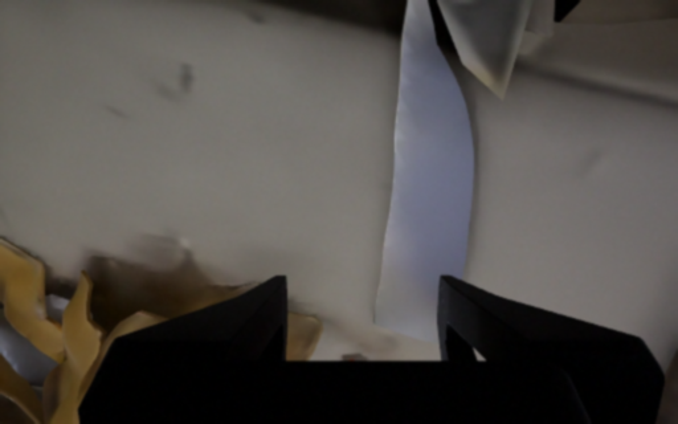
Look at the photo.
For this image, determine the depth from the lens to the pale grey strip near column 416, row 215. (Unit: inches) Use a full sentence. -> From the lens, the pale grey strip near column 416, row 215 is about 8.7 in away.
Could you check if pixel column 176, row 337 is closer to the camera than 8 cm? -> No
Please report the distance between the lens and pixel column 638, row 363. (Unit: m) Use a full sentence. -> From the viewpoint of this photo, pixel column 638, row 363 is 0.107 m away.
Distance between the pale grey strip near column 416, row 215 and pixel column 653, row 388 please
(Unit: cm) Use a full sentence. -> The distance from the pale grey strip near column 416, row 215 to pixel column 653, row 388 is 11.8 cm.
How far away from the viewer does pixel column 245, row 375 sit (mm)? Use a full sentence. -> Pixel column 245, row 375 lies at roughly 103 mm from the camera.
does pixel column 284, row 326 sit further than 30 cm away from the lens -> No
